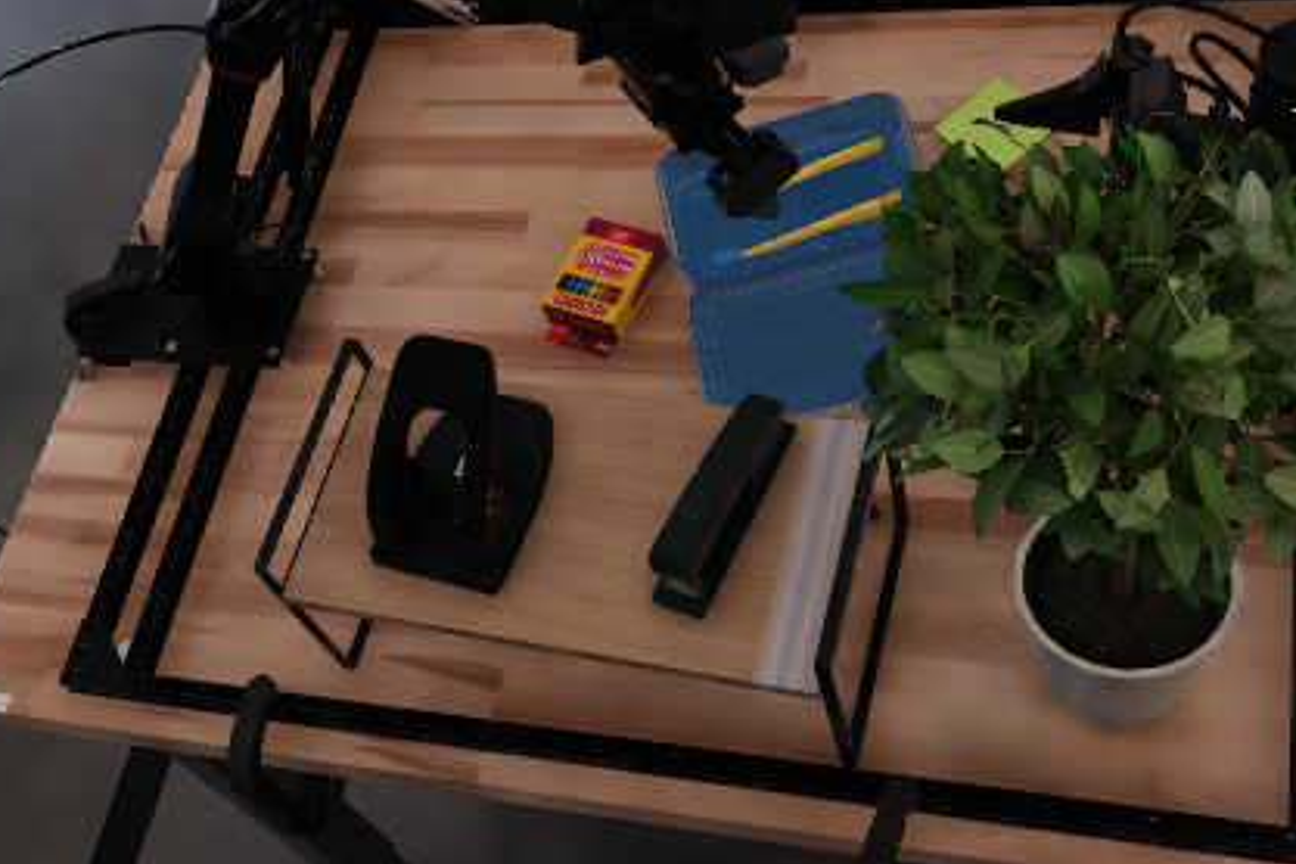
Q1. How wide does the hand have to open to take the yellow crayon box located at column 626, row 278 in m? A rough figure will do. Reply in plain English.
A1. I'd say 0.08m.

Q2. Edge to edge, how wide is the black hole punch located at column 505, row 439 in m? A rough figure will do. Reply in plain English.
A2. I'd say 0.13m.

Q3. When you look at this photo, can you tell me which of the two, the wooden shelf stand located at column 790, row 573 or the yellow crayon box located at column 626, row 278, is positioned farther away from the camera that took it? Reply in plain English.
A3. The more distant is the yellow crayon box.

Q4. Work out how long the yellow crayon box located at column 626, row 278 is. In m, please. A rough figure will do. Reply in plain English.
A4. It measures roughly 0.12m.

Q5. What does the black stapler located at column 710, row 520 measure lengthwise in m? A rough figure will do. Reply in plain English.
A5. My estimate is 0.16m.

